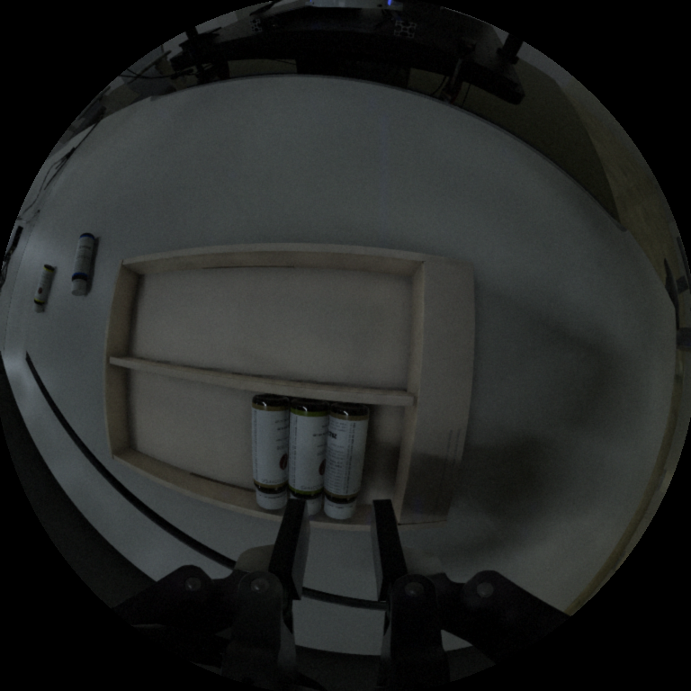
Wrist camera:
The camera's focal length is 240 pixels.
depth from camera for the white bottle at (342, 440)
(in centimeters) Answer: 13.3 cm, roughly.
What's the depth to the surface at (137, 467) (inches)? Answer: About 5.1 in.
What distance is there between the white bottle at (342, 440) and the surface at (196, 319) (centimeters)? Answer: My estimate is 13.8 cm.
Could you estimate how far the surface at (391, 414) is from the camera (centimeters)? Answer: 15.8 cm or so.
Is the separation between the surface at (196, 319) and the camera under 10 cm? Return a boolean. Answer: False
